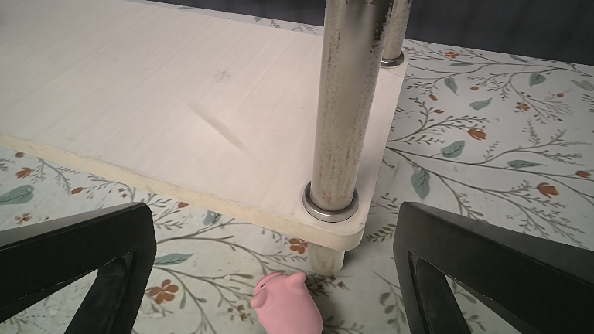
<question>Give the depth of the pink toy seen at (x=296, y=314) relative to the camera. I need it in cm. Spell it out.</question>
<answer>nineteen centimetres</answer>
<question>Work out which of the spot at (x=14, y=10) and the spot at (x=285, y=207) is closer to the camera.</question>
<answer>the spot at (x=285, y=207)</answer>
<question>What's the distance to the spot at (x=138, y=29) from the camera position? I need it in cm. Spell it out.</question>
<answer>thirty-two centimetres</answer>
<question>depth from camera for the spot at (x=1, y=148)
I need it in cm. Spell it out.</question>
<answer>thirty-one centimetres</answer>
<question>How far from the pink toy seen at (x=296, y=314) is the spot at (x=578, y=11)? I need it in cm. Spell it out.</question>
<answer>forty-eight centimetres</answer>
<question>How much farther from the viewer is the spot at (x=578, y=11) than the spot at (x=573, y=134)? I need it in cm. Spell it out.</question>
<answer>nine centimetres</answer>
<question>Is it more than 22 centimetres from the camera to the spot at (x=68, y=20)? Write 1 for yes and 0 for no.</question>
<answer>1</answer>
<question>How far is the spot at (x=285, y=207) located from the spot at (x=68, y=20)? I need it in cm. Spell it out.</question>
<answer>thirty centimetres</answer>
